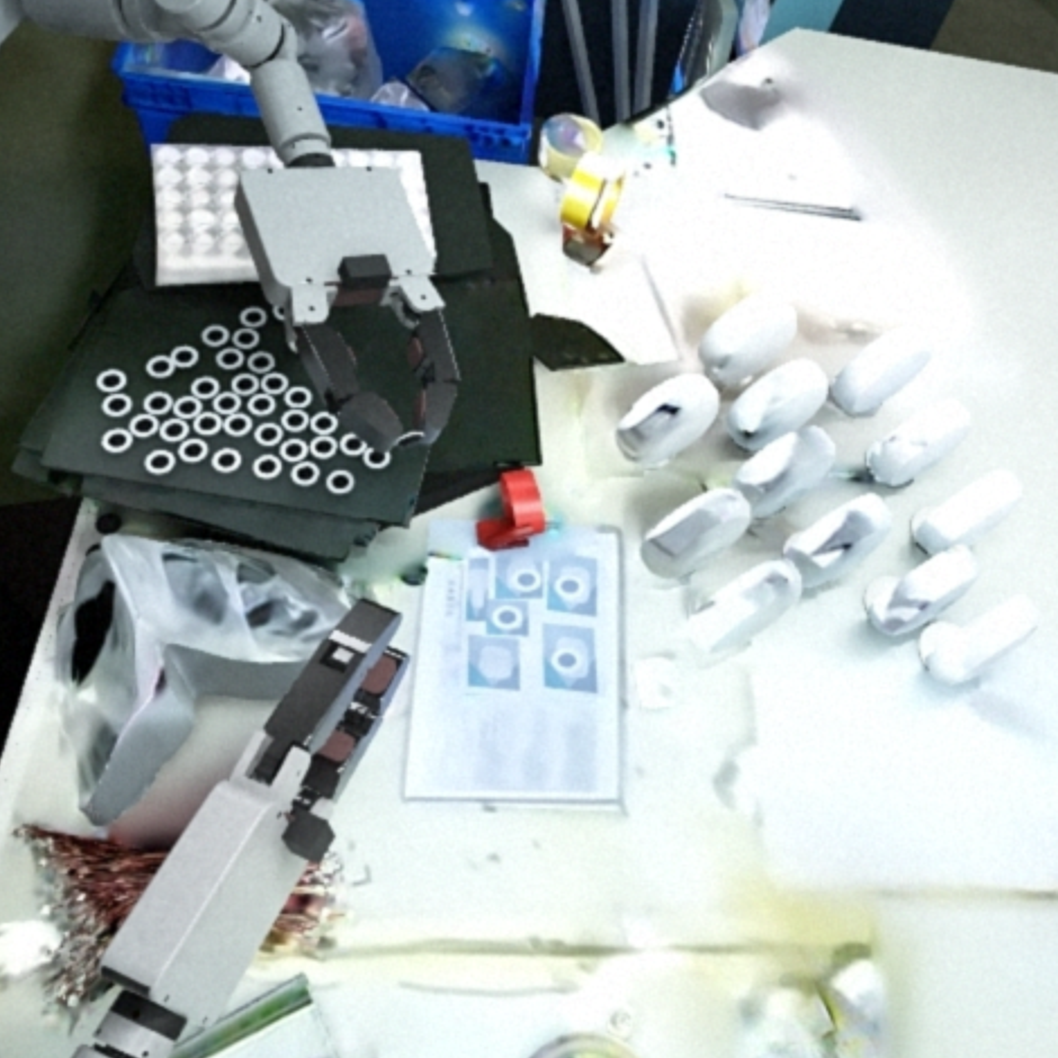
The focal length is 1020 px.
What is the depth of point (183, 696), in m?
0.94
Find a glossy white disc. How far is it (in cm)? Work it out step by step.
Pixel: (644, 446)
Opposite edges: (624, 459), (708, 382)
Apparent size = sqrt((708 - 624)**2 + (459 - 382)**2) = 114 px
True size ~ 13.0 cm
Depth = focal length * true size / apparent size = 1020 * 13.0 / 114 = 116.3 cm
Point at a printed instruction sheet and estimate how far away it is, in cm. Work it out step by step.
Pixel: (539, 638)
Opposite edges: (515, 807), (527, 547)
Apparent size = sqrt((527 - 515)**2 + (807 - 547)**2) = 260 px
True size ~ 27.7 cm
Depth = focal length * true size / apparent size = 1020 * 27.7 / 260 = 108.7 cm
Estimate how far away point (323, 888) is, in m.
0.90
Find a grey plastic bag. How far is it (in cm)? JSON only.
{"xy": [181, 626], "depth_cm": 90.4}
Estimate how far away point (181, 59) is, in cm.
150.7
